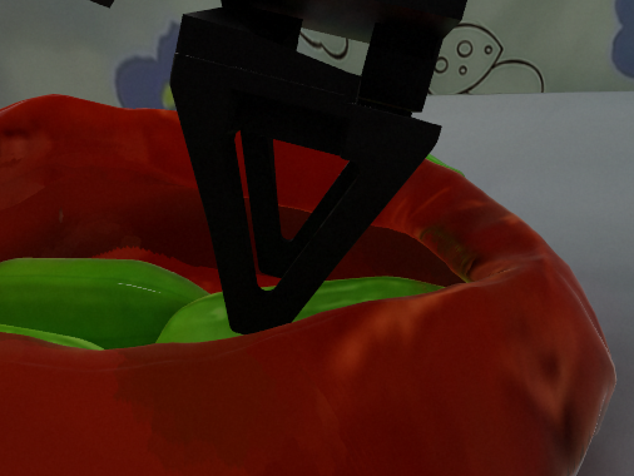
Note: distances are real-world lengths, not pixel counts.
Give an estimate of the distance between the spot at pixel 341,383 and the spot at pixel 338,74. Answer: 7.3 centimeters.
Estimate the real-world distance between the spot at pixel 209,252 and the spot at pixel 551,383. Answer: 23.5 centimeters.
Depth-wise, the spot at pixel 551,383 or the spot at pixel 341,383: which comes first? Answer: The spot at pixel 341,383.
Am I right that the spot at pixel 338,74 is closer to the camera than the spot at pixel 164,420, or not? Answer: No.
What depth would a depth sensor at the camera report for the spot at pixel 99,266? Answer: 24.0 centimeters.
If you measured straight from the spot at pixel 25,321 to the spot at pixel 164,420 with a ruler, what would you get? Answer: 15.8 centimeters.
